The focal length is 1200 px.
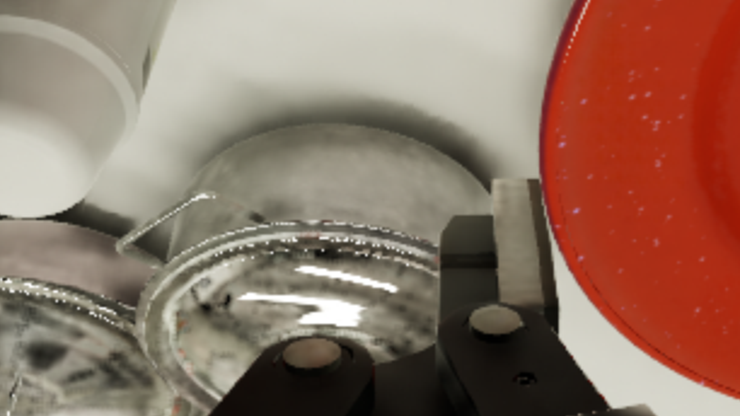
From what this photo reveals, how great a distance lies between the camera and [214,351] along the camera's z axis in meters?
0.298

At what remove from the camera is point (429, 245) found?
10.64 inches

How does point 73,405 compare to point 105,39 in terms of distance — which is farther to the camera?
point 73,405

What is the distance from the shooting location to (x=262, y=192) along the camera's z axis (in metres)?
0.282

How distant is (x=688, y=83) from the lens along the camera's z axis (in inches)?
10.32

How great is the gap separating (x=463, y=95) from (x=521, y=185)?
13.4cm

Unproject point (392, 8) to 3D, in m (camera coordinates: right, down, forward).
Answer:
(0.005, -0.045, 0.270)

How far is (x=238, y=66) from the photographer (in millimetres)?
287

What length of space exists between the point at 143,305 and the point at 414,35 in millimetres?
93

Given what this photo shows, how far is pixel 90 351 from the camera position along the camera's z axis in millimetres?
326

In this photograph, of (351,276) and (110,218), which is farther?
(110,218)

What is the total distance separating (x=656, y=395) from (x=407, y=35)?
0.562 ft

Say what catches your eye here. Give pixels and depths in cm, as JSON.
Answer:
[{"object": "small steel pot", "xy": [373, 204], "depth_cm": 27.7}]

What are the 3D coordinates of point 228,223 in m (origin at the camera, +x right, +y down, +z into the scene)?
(-0.033, 0.004, 0.281)

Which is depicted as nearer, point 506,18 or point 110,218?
point 506,18

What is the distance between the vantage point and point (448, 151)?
30.4 cm

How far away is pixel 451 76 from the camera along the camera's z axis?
0.285m

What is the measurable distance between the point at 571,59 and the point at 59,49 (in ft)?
0.330
